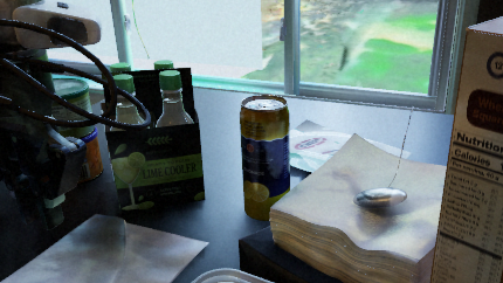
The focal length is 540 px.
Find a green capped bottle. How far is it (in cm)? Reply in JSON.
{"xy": [173, 103], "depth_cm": 64.9}
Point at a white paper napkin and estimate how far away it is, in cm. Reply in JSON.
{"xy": [102, 278], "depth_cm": 54.7}
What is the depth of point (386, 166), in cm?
59.3
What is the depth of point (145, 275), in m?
0.559
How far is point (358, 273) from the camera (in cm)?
48.8
